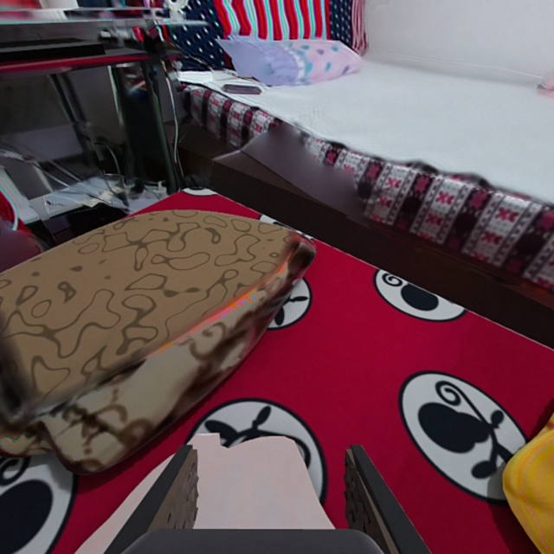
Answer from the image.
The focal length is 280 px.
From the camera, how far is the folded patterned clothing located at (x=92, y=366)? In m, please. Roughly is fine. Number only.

0.25

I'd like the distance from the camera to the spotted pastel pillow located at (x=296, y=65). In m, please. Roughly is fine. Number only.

1.34

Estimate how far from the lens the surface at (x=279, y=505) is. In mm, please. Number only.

212

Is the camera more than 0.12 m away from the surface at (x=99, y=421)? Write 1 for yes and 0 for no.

1

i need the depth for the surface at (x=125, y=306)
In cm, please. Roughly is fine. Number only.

30

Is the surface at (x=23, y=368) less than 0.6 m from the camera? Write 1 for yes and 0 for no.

1

